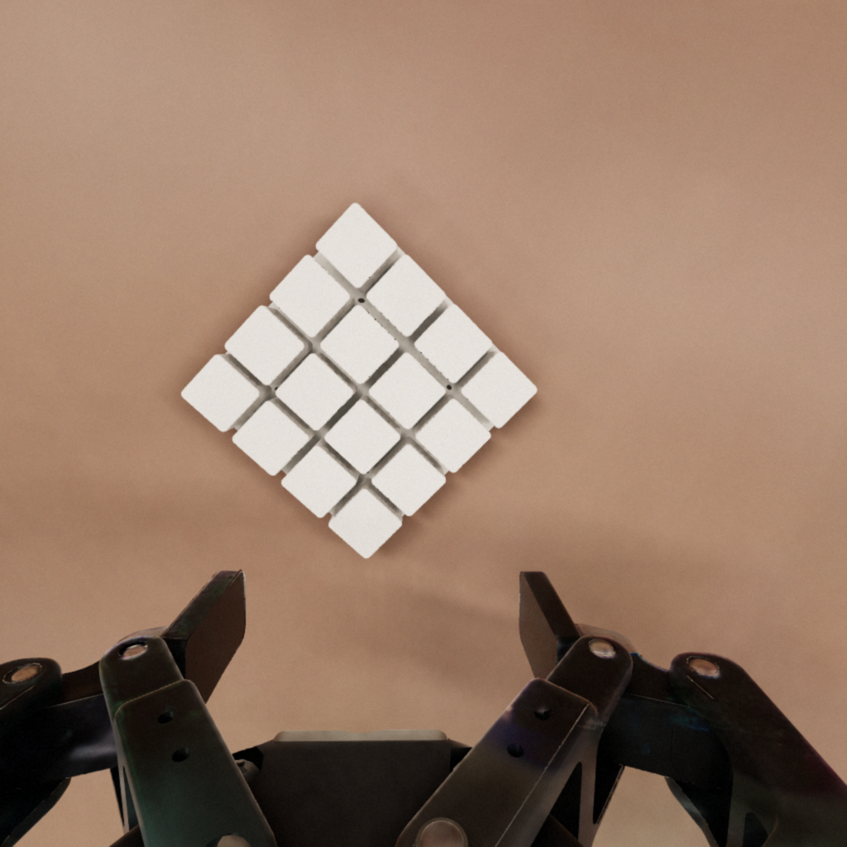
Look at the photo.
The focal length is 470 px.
The left/right displacement of the spot at (437,441) relative to the tool tip is 2.0 cm right.
The TCP, moving up or down in the tool frame to center on the spot at (180,301), needs to go 10.3 cm up.
In the pointing direction, the distance still to close between the jaws and the spot at (687,445) is 10.8 cm.
Lining up the fingers on the spot at (687,445) means moving them 16.2 cm right and 2.5 cm up.
